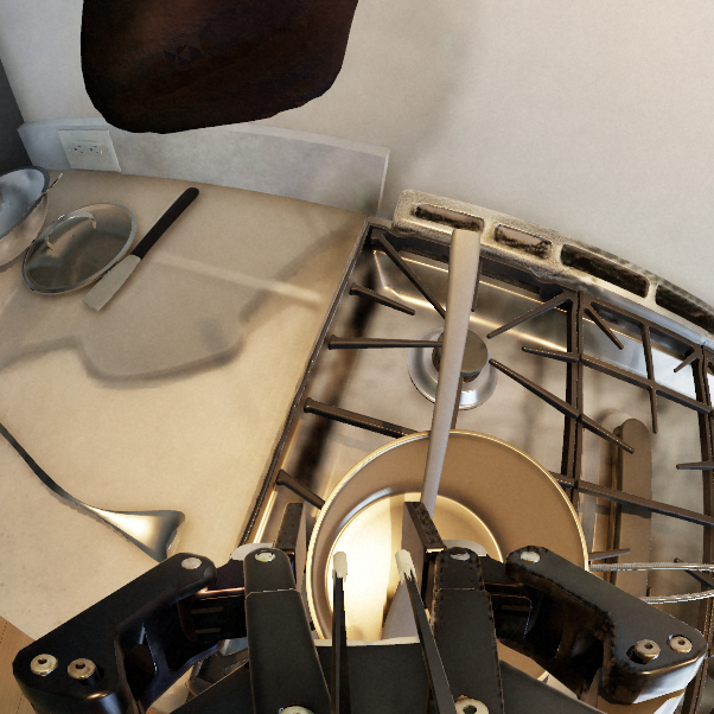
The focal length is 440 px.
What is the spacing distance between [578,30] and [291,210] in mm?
430

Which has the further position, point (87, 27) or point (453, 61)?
point (453, 61)

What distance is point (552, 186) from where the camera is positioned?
484 millimetres

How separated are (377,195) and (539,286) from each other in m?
0.238

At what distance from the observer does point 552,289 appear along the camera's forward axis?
19.77 inches

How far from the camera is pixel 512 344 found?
53.5cm

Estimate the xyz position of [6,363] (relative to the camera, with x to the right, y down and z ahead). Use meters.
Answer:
(-0.430, -0.002, 0.415)

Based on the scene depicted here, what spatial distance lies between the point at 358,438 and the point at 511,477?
0.652ft

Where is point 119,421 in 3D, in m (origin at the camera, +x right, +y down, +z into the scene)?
(-0.243, 0.063, 0.396)

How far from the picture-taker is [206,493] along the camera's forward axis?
36.9cm

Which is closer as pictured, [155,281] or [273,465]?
[273,465]

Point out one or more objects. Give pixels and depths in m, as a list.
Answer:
- lid (46, 265): 0.477 m

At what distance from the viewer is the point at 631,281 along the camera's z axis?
0.489m

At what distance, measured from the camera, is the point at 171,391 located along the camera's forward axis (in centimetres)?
41.9

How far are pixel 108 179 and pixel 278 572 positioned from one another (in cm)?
73.8

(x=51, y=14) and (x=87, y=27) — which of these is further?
(x=51, y=14)

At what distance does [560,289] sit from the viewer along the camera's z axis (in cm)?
49.8

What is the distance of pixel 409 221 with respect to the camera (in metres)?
0.510
